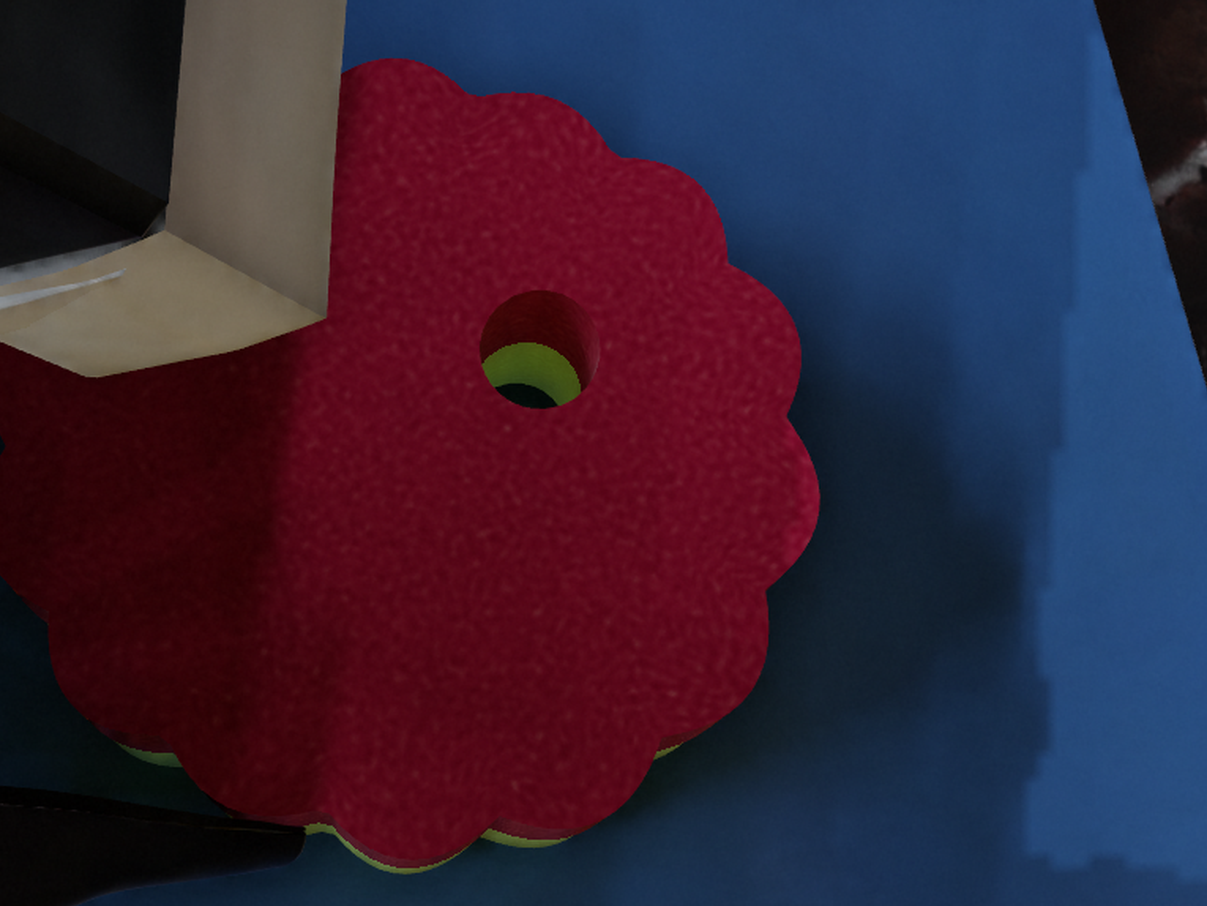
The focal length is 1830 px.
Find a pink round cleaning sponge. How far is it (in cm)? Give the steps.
Position in the image: (450, 690)
Edges: (98, 729), (727, 254)
Size in the image = √((727 − 98)² + (729 − 254)²) = 788 px
Actual size ≈ 9.8 cm
Depth = focal length × actual size ÷ size in the image = 1830 × 9.8 ÷ 788 = 22.8 cm
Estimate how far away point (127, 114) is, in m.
0.120
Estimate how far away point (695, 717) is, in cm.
21.9
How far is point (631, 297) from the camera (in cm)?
23.5
